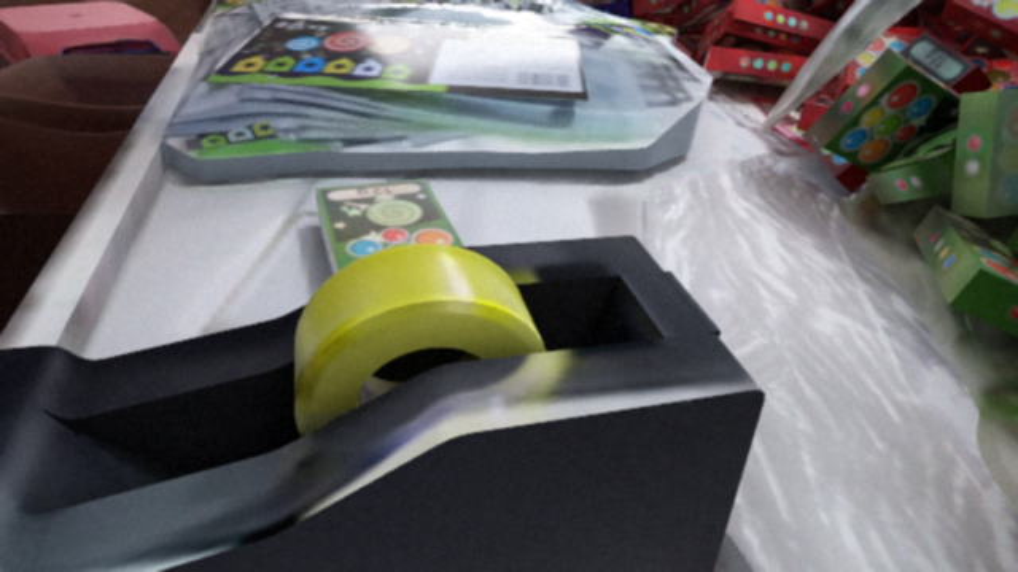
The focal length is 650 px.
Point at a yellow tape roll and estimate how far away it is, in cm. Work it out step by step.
Position in the image: (415, 297)
Edge pixels: (294, 359), (513, 284)
Apparent size = √((513 − 294)² + (359 − 284)²) = 231 px
True size ≈ 4.1 cm
Depth = focal length × true size ÷ apparent size = 650 × 4.1 ÷ 231 = 11.5 cm
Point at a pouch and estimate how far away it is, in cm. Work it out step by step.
Position in the image: (385, 59)
Edge pixels: (238, 50), (582, 66)
Apparent size = √((582 − 238)² + (66 − 50)²) = 344 px
True size ≈ 19.0 cm
Depth = focal length × true size ÷ apparent size = 650 × 19.0 ÷ 344 = 35.9 cm
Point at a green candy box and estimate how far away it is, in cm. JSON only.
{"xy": [897, 131], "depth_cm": 30.0}
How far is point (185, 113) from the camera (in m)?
0.32
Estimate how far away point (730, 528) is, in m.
0.16
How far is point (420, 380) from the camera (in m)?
0.11
